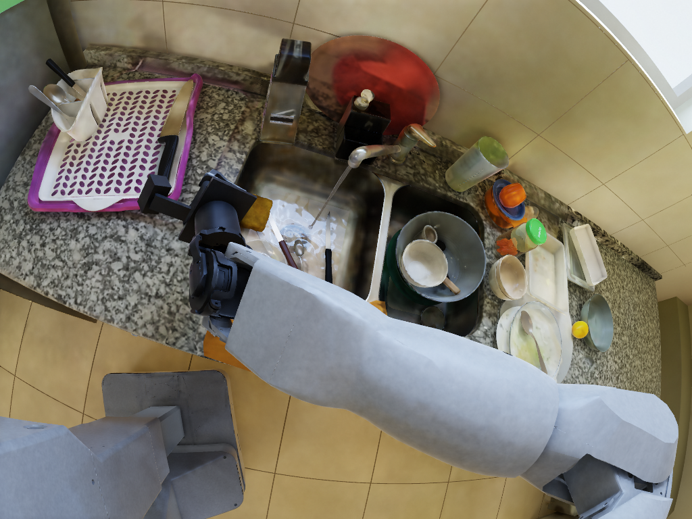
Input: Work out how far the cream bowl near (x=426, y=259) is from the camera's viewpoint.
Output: 72.8cm
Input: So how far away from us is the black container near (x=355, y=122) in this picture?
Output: 61.9cm
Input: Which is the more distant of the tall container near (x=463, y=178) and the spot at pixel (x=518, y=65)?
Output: The tall container near (x=463, y=178)
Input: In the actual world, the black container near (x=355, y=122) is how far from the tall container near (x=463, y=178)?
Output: 29.1cm
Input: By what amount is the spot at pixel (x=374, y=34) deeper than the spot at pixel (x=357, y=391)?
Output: 29.2cm
